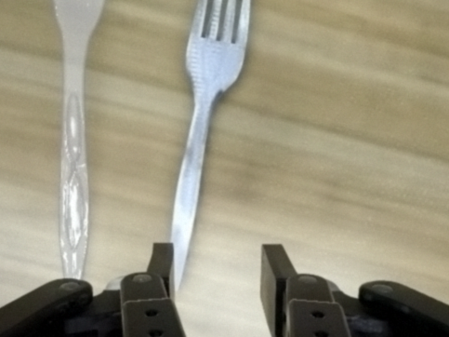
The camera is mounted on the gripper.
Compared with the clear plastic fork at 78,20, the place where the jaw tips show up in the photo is lower.
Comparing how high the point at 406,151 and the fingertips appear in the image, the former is higher.
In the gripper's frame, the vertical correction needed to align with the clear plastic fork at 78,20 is 99 mm up.
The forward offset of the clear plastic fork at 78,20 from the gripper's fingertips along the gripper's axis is 53 mm.
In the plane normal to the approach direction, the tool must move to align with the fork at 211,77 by 0 mm left and 73 mm up.
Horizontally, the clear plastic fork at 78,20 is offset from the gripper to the left.
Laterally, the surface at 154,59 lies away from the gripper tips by 27 mm left.
